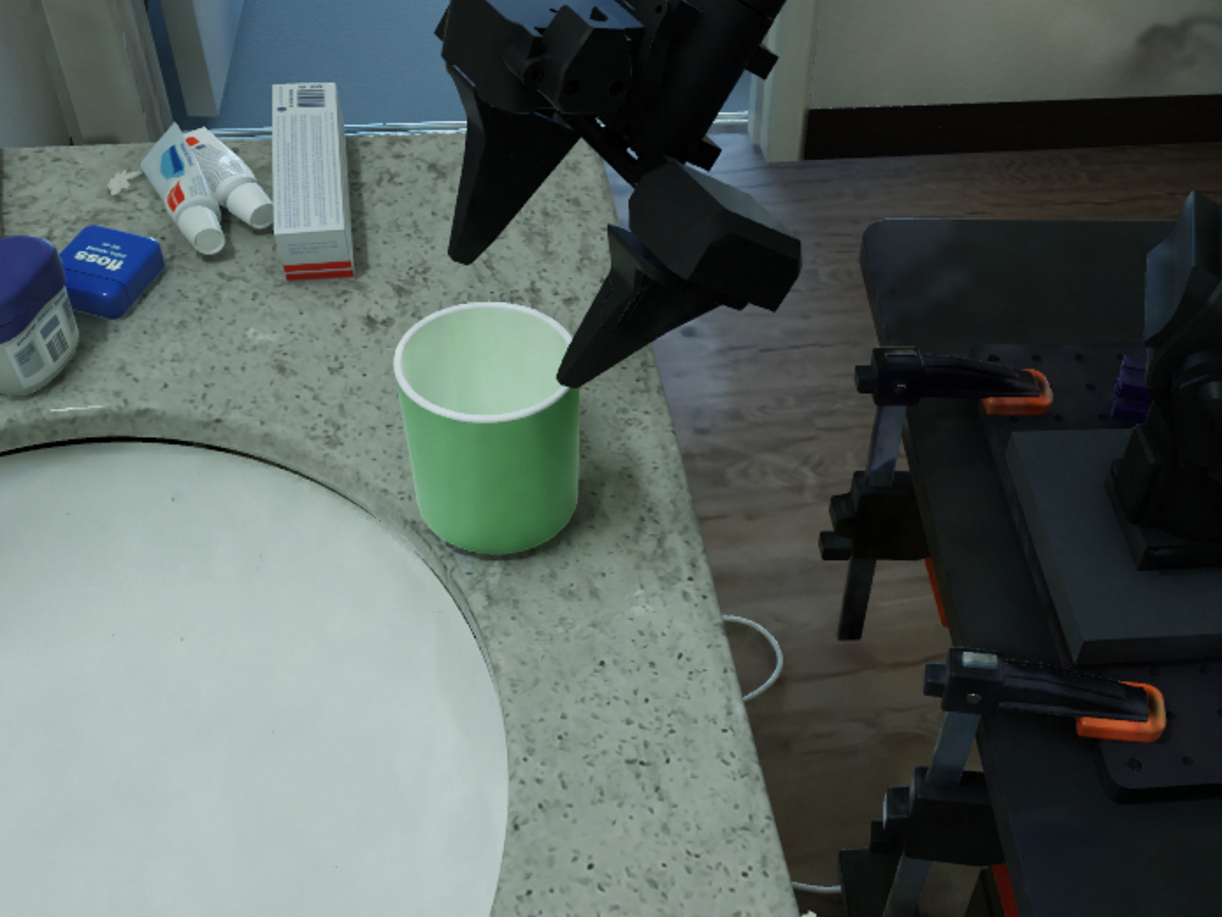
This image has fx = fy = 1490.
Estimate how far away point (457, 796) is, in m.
0.68
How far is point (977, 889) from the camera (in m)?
1.04
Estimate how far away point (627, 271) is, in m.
0.55
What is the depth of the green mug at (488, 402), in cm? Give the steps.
Actual size: about 10.9 cm
Endpoints: (475, 302), (510, 553)
Size in the image = sqrt((510 - 475)^2 + (553 - 302)^2) = 253 px
Distance = focal length * actual size / size in the image = 1490 * 10.9 / 253 = 64.2 cm
